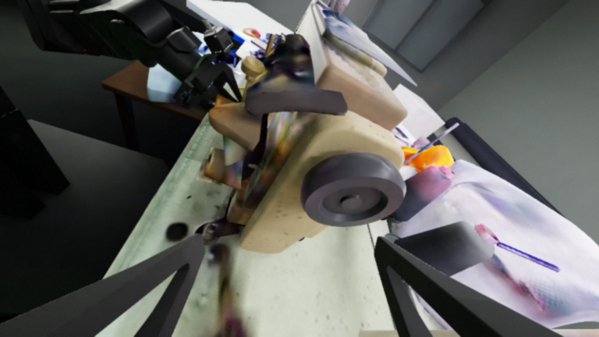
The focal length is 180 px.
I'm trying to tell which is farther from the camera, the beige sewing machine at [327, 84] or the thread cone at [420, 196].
thread cone

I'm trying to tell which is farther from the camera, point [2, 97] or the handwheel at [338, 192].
point [2, 97]

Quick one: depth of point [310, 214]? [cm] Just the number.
17.1

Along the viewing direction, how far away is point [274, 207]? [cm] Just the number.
23.8

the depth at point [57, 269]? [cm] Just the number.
55.0

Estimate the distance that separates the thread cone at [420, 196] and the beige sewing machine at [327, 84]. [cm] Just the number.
33.9

